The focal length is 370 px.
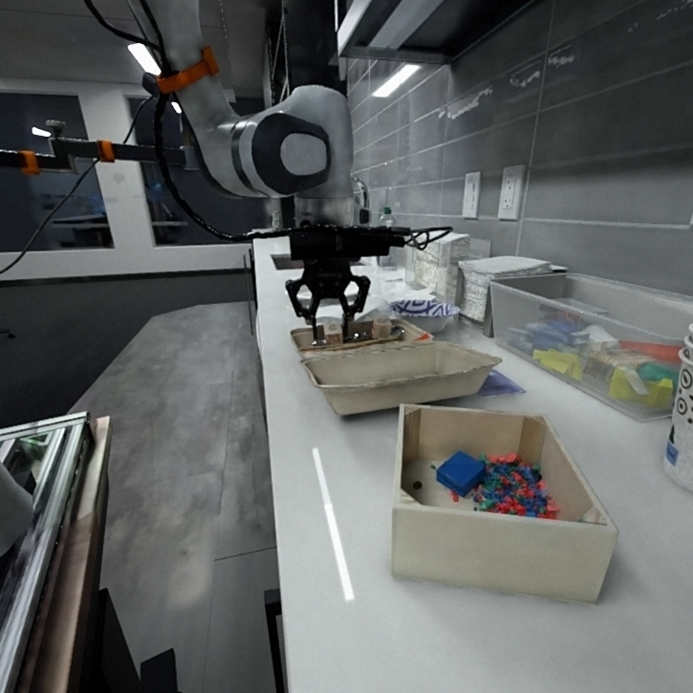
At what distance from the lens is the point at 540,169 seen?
2.530 ft

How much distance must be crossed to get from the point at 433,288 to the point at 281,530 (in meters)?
0.88

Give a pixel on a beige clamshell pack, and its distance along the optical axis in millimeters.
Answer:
[428,367], 561 millimeters

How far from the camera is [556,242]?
748 mm

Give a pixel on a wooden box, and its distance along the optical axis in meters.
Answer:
(419, 525), 0.234 meters

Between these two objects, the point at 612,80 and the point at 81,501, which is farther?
the point at 612,80

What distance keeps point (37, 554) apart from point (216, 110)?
0.53 metres

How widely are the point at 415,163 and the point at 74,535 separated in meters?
1.40

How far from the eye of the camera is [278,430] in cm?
42.5

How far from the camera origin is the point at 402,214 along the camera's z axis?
1499mm

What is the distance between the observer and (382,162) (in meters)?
1.66

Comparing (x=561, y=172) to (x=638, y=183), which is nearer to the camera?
(x=638, y=183)

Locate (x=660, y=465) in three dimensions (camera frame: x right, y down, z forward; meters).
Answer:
(0.308, 0.116, 0.359)

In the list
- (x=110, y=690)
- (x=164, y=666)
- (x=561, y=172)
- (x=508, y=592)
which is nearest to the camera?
(x=508, y=592)

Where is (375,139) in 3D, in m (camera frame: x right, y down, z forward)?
(0.134, -0.974, 1.728)

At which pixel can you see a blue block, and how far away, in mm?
(458, 466), 329 mm

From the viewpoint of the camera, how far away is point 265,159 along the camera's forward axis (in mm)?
420

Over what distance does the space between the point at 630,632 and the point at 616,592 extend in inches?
1.02

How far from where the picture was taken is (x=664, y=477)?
34.3 centimetres

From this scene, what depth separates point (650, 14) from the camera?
541 mm
